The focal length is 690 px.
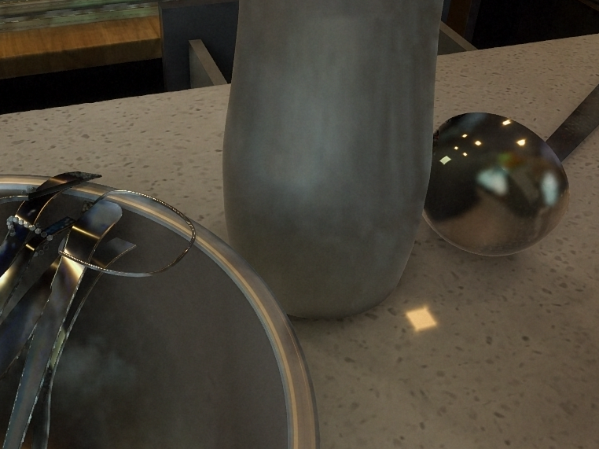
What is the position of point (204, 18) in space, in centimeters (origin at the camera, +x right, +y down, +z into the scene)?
(-9.0, -19.6, 64.9)

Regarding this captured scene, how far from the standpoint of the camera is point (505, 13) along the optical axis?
2.31m

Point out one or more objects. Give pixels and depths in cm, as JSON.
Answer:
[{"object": "steel ladle", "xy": [508, 193], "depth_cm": 28.2}]

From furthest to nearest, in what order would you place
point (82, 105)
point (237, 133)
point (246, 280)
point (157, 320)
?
point (82, 105), point (237, 133), point (157, 320), point (246, 280)

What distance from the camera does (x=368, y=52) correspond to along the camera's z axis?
21.6cm

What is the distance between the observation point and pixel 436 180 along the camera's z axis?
29.8cm

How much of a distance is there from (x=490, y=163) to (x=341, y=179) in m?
0.08

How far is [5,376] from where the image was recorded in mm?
241

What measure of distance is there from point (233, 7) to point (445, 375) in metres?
0.48

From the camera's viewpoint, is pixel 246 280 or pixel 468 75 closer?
pixel 246 280

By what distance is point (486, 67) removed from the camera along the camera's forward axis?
0.48 m

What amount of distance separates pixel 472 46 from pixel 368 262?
47.2cm

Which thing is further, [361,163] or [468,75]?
[468,75]

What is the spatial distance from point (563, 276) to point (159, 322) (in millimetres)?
189

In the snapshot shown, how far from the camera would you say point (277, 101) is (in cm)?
23.0

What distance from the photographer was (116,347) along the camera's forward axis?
23.8 cm

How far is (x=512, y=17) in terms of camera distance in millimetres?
2330

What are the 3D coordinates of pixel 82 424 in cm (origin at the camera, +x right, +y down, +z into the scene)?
(-7.5, 6.9, 23.5)
